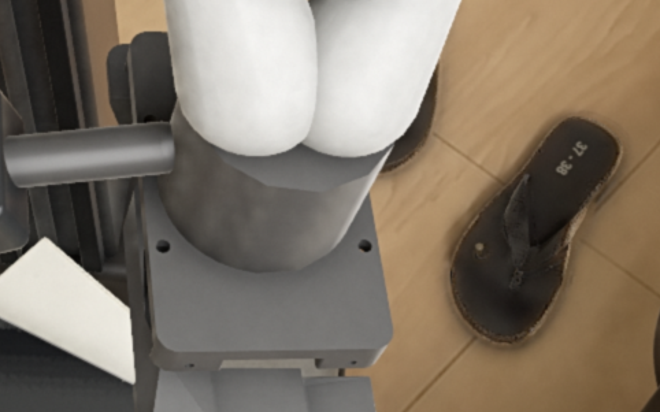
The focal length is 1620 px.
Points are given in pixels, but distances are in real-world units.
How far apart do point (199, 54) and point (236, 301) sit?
0.079 m

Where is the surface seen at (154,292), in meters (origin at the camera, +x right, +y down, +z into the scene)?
(-0.047, 0.023, 0.430)

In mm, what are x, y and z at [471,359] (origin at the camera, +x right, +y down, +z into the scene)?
(135, 147, 1588)

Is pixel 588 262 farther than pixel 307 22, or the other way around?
pixel 588 262

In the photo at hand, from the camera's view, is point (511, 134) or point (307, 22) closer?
point (307, 22)

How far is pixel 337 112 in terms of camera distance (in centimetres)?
39.7

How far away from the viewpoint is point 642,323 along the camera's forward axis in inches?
63.63

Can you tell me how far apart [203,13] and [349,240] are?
3.85 inches

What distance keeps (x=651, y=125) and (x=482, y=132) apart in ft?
0.581

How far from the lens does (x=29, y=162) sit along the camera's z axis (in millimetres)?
420

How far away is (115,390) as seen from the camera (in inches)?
26.75

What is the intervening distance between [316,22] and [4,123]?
0.298 feet

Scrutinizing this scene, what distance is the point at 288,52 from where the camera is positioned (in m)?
0.388

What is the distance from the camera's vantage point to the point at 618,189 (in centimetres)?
169.7

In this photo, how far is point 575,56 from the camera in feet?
5.859

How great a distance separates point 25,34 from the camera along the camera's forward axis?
1061 mm

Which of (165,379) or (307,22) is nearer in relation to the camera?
(307,22)

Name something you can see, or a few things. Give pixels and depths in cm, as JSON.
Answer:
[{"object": "black sandal", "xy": [503, 288], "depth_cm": 161.1}]
